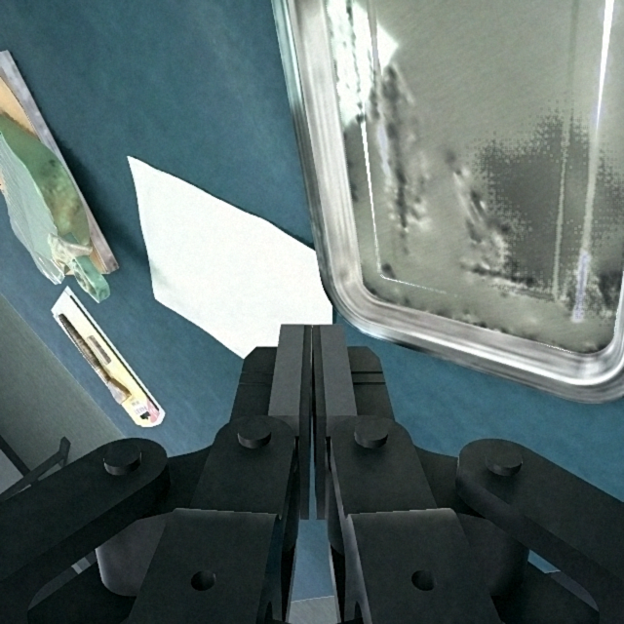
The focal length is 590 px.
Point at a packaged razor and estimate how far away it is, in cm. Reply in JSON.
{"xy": [65, 314], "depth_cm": 73.7}
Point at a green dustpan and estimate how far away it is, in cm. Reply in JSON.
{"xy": [48, 220], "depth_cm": 51.7}
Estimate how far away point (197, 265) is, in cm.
48.7
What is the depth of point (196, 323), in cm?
53.9
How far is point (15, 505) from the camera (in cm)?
7.6
